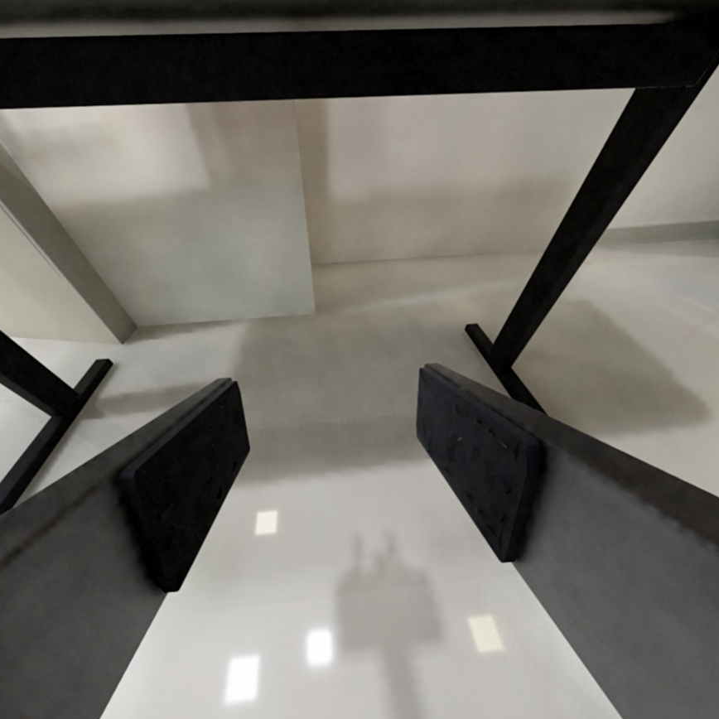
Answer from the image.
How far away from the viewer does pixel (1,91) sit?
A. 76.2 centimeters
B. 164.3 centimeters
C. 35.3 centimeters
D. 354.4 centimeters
C
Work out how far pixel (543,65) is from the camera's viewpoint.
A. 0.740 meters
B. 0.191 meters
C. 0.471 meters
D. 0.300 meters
C
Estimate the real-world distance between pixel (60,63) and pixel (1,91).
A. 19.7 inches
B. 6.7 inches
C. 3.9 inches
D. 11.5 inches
C
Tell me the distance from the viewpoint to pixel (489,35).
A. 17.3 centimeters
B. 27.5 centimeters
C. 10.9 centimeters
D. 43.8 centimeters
D
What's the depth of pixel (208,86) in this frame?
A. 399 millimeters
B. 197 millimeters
A
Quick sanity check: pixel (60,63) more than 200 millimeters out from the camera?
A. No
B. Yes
B
